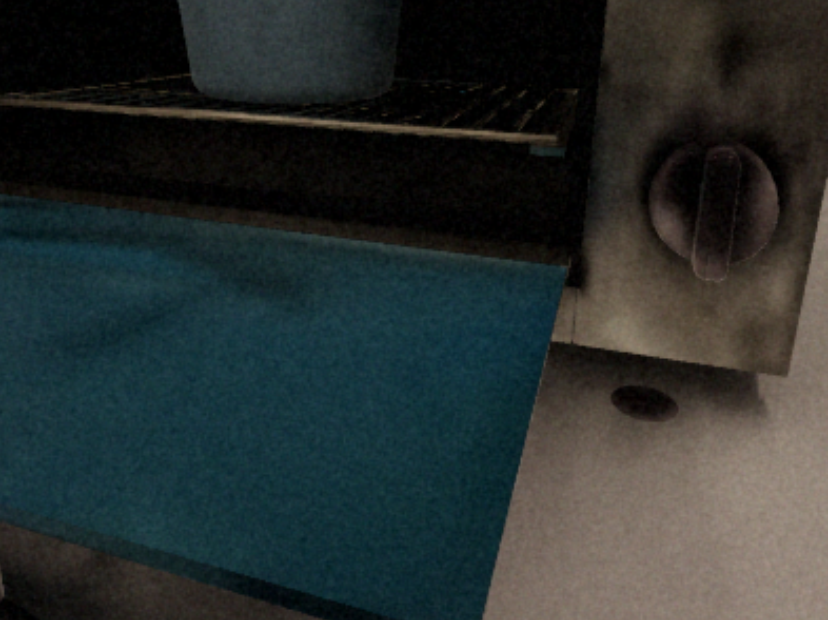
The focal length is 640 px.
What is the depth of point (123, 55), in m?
0.391
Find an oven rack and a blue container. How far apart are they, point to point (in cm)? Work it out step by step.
Oven rack: pixel (72, 98), depth ≈ 31.2 cm
Blue container: pixel (323, 53), depth ≈ 28.5 cm
Offset in the image plane ≈ 12.6 cm
Depth offset = 31.2 - 28.5 = 2.7 cm
Total distance = √(offset in the image plane² + depth offset²) = √(12.6² + 2.7²) = 12.9 cm
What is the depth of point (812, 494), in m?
0.167
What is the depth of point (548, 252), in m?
0.203
